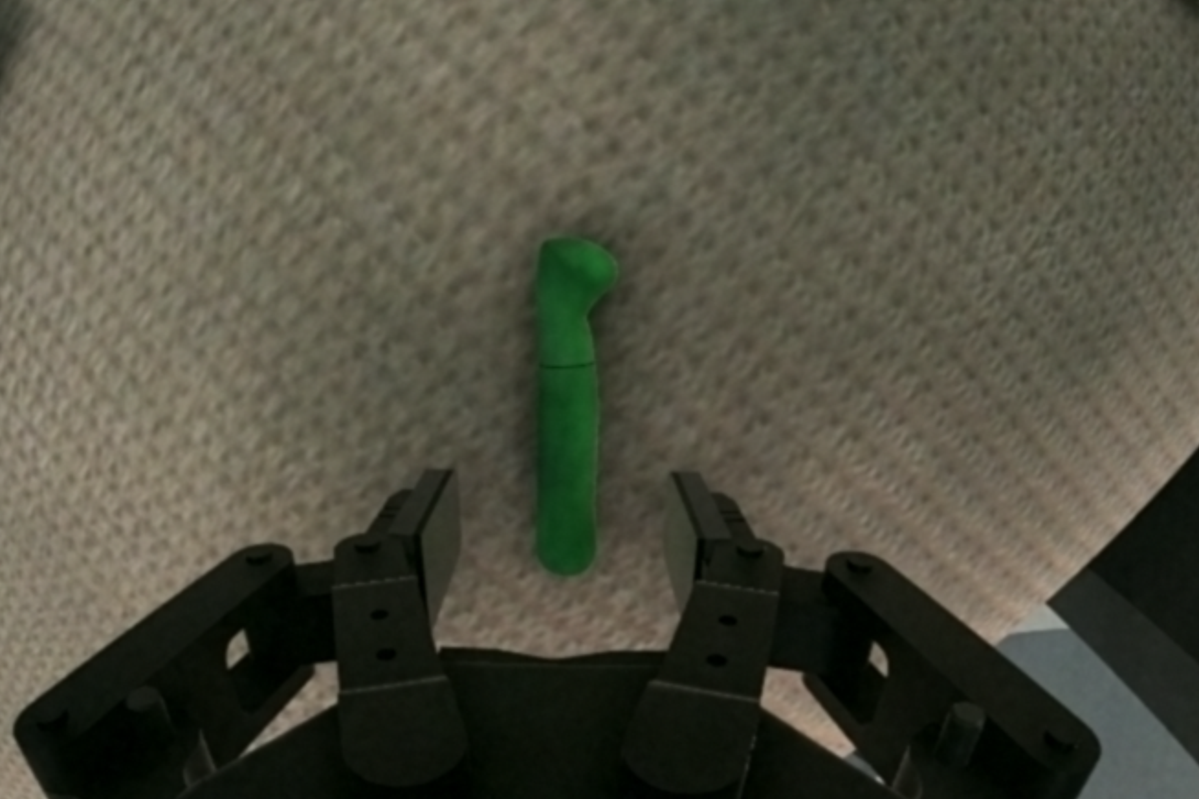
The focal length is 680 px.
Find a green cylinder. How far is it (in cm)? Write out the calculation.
Pixel: (571, 420)
Opposite edges: (537, 470), (595, 470)
Apparent size = 595 − 537 = 58 px
Real size ≈ 1.4 cm
Distance from the camera = focal length × real size ÷ apparent size = 680 × 1.4 ÷ 58 = 16.4 cm
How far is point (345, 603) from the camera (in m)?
0.086
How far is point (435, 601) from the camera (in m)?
0.131
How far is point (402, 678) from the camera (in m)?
0.072
